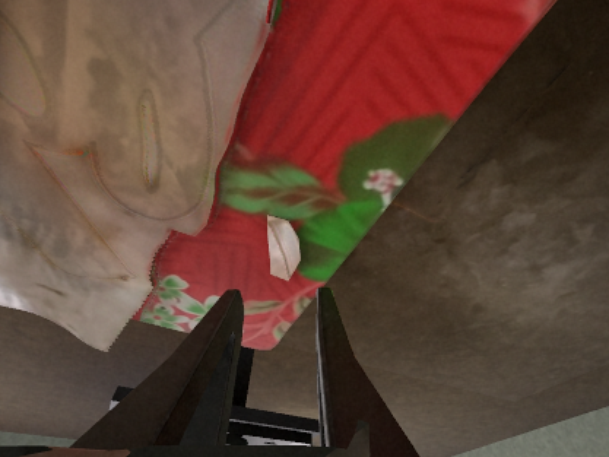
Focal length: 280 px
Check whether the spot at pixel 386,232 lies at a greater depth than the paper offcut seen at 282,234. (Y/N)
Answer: Y
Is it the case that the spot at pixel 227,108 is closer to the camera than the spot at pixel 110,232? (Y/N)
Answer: Y
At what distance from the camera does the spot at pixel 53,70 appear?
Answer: 8.5 cm
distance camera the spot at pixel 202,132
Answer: 9.6 cm
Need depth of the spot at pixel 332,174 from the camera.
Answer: 10.9 cm
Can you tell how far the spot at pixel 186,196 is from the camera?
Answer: 11.3 cm
